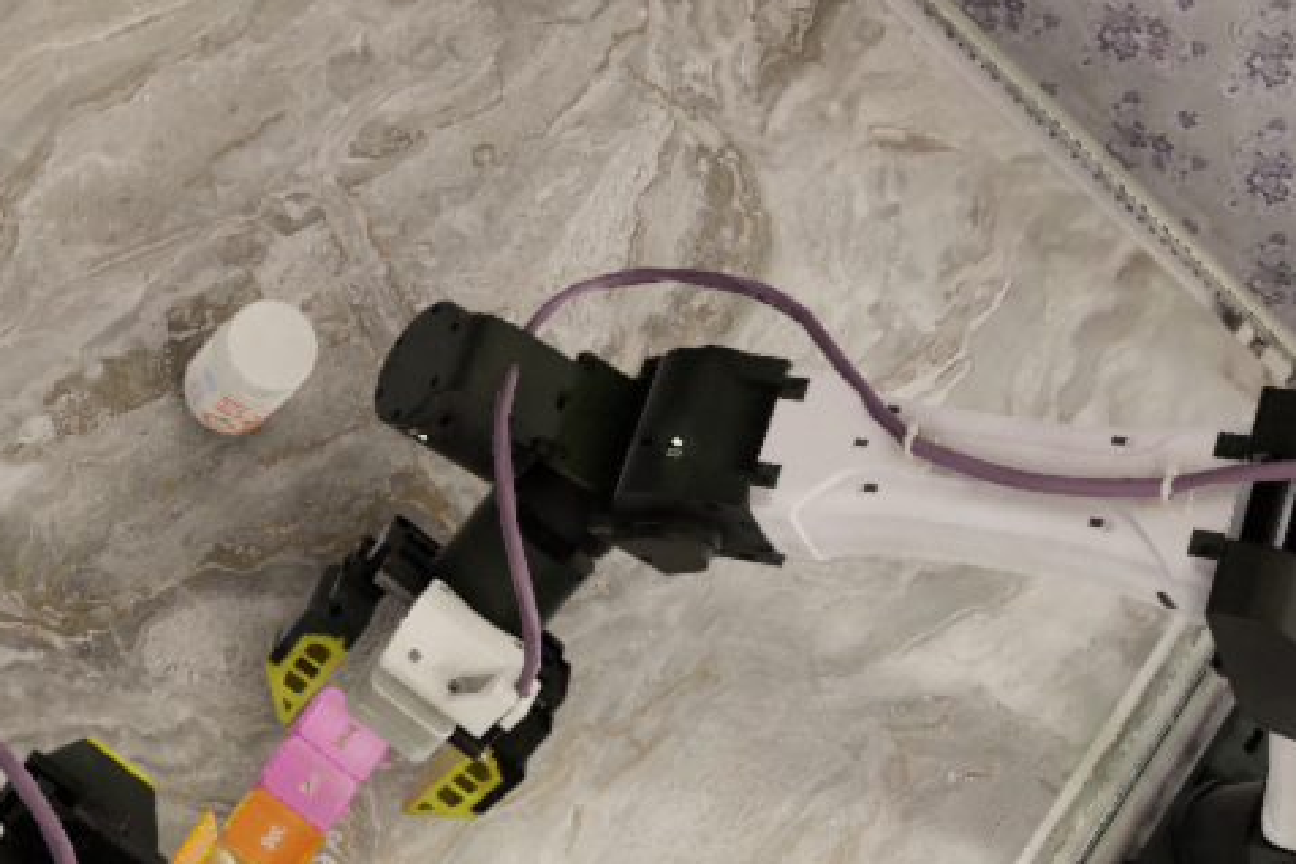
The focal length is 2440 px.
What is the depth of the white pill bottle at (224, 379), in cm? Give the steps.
True span ≈ 4.1 cm
Edge pixels: (198, 353), (263, 418)
Apparent span = sqrt((263 - 198)^2 + (418 - 353)^2) = 92 px
Depth = focal length * true span / apparent span = 2440 * 4.1 / 92 = 108.7 cm
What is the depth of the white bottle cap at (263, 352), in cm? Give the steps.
True span ≈ 4.2 cm
Edge pixels: (233, 383), (301, 315)
Apparent span = sqrt((301 - 233)^2 + (383 - 315)^2) = 96 px
Depth = focal length * true span / apparent span = 2440 * 4.2 / 96 = 106.8 cm
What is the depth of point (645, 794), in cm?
116.6
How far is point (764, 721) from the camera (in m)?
1.195
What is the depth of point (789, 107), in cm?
126.9
